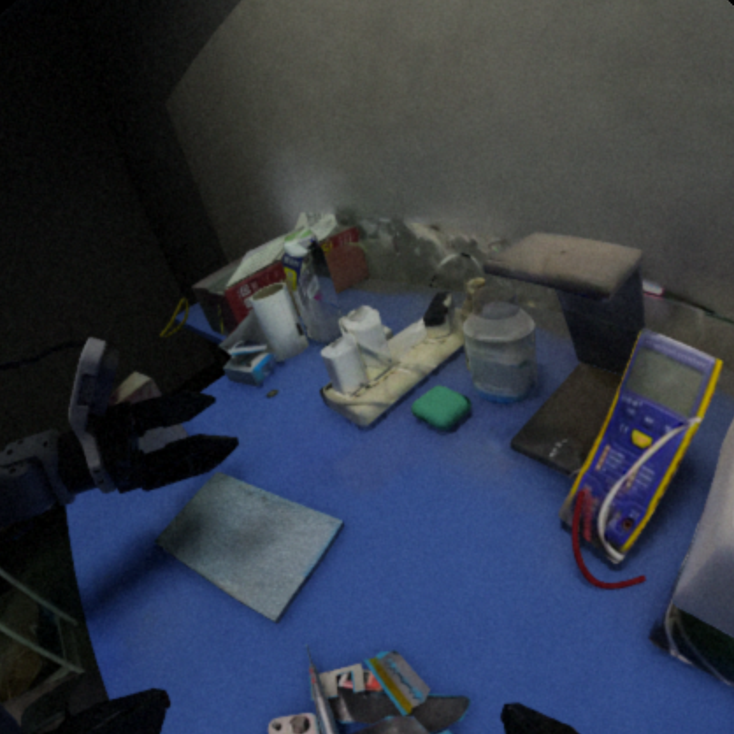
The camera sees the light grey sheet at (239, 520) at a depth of 32.3 centimetres.
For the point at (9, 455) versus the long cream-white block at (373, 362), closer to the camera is the point at (9, 455).
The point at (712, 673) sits 11.2 centimetres from the camera.
